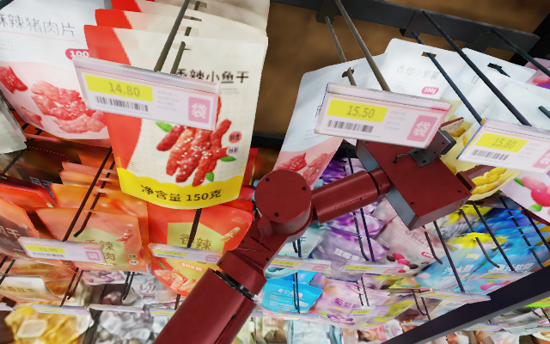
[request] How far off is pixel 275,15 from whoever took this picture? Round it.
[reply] 0.48 m
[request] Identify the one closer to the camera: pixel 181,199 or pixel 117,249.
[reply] Pixel 181,199
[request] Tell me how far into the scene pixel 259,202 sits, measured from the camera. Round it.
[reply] 0.30 m
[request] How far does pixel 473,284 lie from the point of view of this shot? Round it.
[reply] 0.70 m
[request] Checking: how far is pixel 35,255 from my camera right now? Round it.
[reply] 0.43 m
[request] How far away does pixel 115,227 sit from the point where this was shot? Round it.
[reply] 0.51 m
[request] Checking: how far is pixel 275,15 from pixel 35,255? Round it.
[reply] 0.51 m
